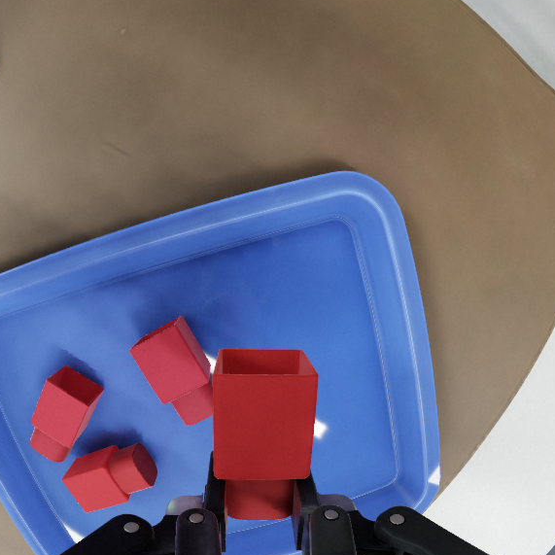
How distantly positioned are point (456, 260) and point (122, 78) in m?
0.273

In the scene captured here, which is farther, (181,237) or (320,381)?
(320,381)

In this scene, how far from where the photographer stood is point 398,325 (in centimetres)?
22.2

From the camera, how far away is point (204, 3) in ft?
0.699

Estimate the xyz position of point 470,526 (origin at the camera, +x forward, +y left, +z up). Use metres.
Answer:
(0.281, -0.210, -0.256)

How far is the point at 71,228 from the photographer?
0.211 m

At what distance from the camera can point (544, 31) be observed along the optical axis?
592 millimetres

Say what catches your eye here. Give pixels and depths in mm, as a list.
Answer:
- red block (278,381): 104 mm

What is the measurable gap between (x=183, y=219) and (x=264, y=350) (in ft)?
0.310

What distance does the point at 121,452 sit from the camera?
206mm

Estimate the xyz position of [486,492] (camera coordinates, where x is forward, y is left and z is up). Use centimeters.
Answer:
(27.9, -21.5, -21.1)

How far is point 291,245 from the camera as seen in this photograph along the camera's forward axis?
0.229 metres

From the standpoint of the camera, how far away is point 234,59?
0.721 feet

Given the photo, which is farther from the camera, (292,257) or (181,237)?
(292,257)

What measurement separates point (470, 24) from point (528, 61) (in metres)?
0.795

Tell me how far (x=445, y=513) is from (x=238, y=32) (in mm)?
446

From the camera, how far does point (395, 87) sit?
0.777 feet

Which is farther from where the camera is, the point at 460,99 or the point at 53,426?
the point at 460,99
